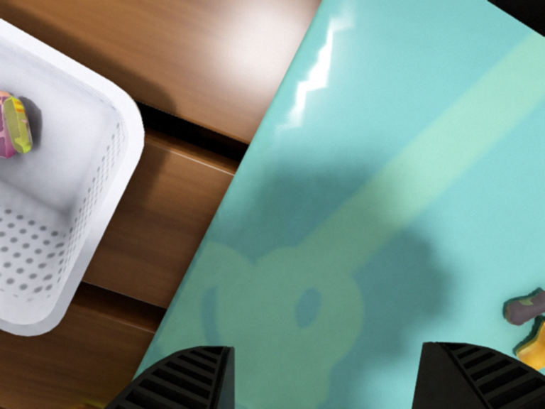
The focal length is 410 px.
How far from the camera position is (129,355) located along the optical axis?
0.171 metres

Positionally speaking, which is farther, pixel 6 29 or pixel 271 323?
pixel 271 323

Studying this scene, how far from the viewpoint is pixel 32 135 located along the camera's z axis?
13.5 centimetres

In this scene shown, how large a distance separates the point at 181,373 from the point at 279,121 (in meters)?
0.088

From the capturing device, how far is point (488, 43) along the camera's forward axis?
0.128 meters

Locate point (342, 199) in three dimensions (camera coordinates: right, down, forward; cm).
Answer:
(2.5, -0.2, 14.4)

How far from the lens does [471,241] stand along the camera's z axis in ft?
0.492

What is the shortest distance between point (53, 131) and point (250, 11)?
75 millimetres

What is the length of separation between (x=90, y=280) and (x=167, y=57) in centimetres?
9.0

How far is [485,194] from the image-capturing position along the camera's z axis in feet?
0.472

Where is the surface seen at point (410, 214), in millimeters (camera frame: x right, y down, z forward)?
(50, 3, 146)

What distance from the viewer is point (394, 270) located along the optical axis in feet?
0.504

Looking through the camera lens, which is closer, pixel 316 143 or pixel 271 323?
pixel 316 143

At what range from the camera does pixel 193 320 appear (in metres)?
0.160

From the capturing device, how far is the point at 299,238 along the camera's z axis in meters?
0.149

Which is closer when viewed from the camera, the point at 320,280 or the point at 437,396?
the point at 437,396

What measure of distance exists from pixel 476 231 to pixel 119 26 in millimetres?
142
